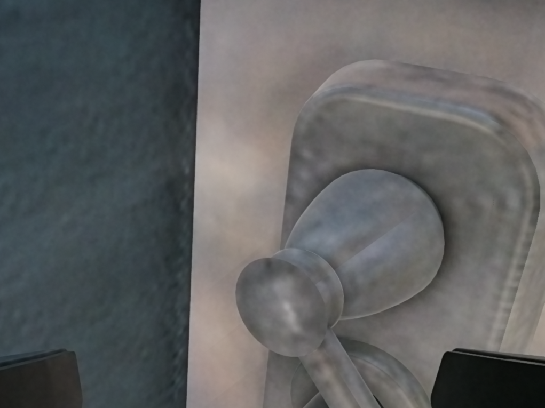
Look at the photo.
**Suppose you drive the end effector forward by 4 centimetres. Would you still come up short of the tap handle located at (320, 272)? (yes/no)**
No

**How much further along its pointing direction must the tool tip go to reach the level of point (2, 155)?**
About 5.5 centimetres.

**What is the fingertip distance to point (18, 301)?**
Approximately 7.7 centimetres.

**how much left or right till im lined up with the tap handle located at (320, 272)**
Should be 1.1 centimetres to the right.

